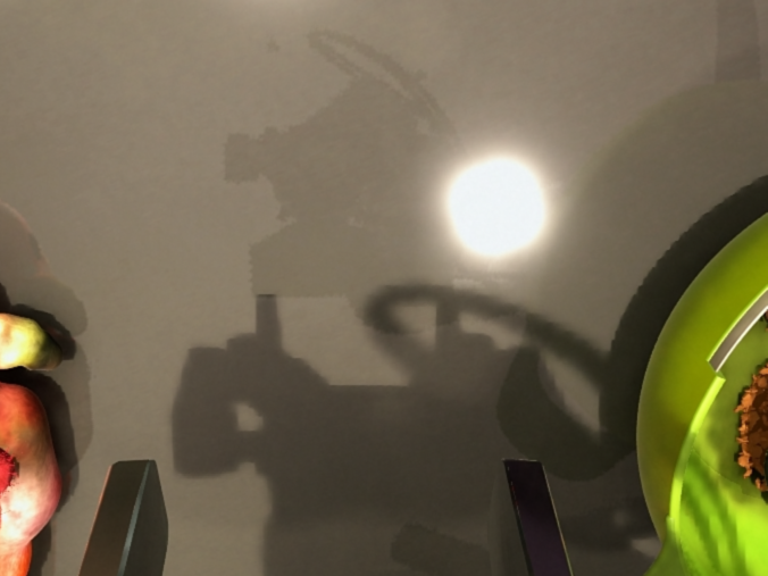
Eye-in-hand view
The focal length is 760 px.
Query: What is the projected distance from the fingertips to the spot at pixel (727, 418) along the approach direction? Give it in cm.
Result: about 13 centimetres
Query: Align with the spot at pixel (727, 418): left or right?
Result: right
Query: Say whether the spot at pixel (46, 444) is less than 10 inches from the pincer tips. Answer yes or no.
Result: yes
